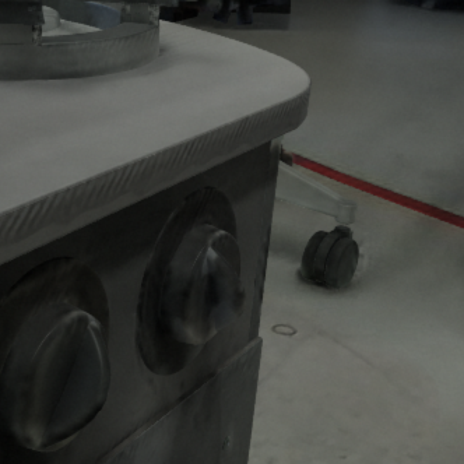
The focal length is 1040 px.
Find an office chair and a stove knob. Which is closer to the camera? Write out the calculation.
Office chair: at (331, 269), depth ≈ 130.5 cm
Stove knob: at (41, 375), depth ≈ 24.5 cm
Comparison: 24.5 < 130.5
Answer: stove knob
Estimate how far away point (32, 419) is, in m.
0.246
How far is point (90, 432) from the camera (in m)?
0.291
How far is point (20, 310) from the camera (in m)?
0.243
